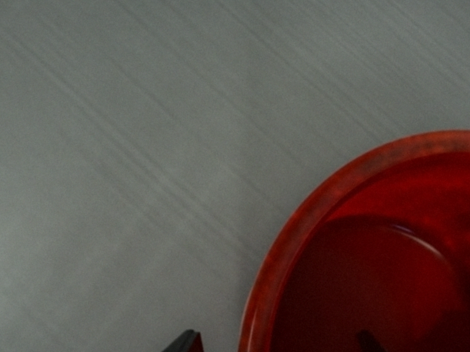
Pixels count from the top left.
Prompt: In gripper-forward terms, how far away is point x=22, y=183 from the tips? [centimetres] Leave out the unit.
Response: 6.4

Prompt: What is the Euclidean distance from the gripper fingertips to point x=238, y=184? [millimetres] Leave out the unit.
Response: 77

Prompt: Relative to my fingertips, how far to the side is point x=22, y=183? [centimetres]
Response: 8.0 to the left

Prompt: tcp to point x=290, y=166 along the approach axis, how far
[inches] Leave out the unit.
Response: 3.1

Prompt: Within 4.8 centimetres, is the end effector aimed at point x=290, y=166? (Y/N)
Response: Y.

